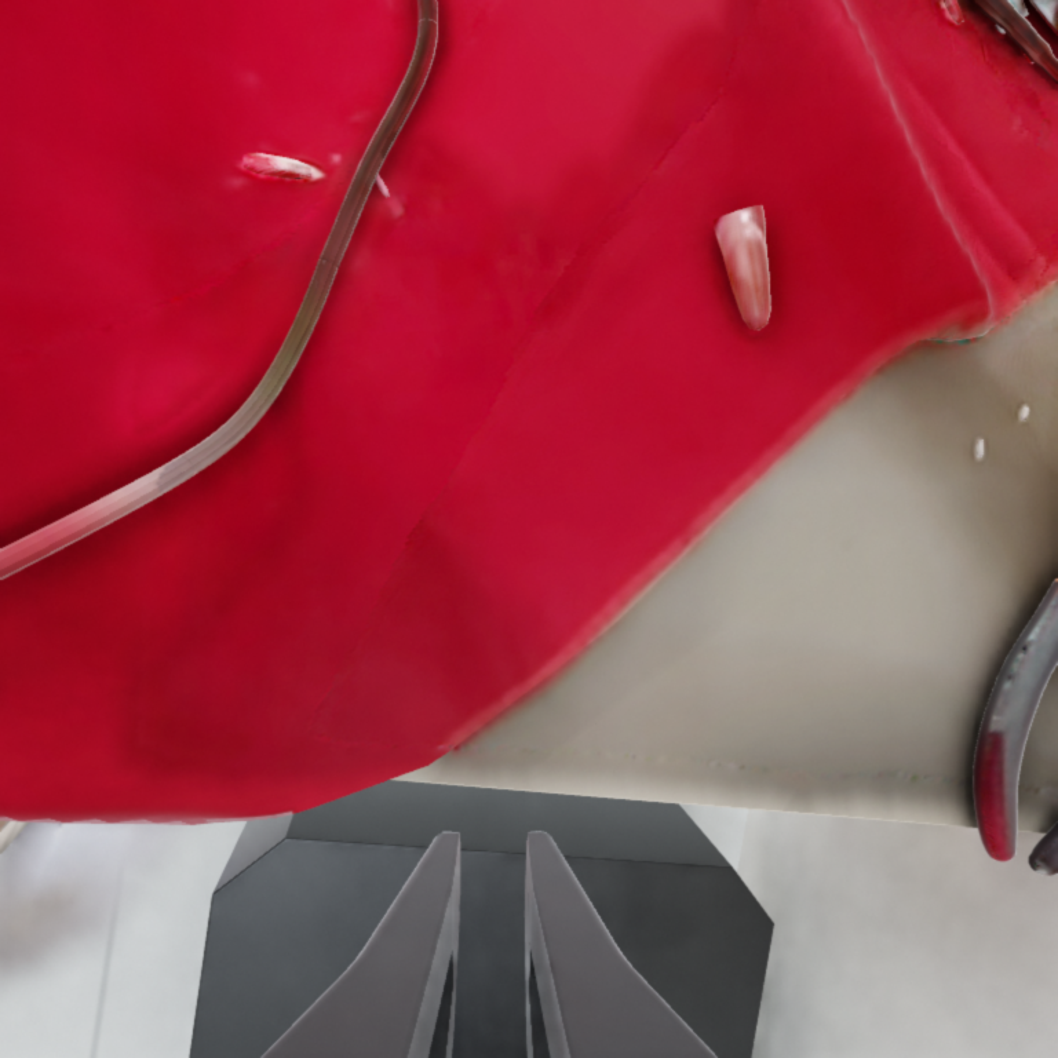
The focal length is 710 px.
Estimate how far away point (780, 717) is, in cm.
19.9
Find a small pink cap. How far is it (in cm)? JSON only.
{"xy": [750, 251], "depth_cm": 17.6}
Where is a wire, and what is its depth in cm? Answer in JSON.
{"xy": [215, 445], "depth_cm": 14.8}
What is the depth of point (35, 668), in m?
0.153
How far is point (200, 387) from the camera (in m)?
0.158
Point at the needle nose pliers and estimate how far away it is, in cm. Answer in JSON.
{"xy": [998, 794], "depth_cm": 20.0}
